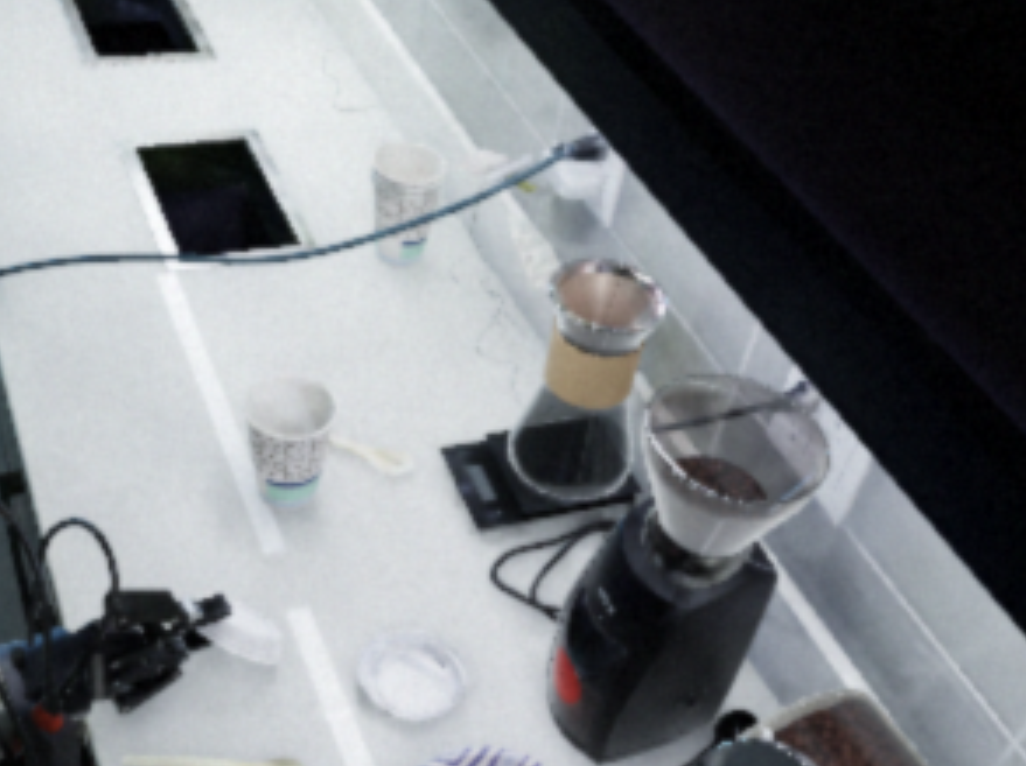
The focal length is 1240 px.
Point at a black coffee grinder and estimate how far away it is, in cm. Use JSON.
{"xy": [660, 606], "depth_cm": 94.9}
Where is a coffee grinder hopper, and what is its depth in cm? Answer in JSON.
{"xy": [765, 424], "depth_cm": 89.3}
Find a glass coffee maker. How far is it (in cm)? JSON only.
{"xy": [593, 438], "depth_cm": 121.6}
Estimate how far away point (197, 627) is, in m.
1.001
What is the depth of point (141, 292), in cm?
141.7
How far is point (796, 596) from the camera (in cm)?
111.2
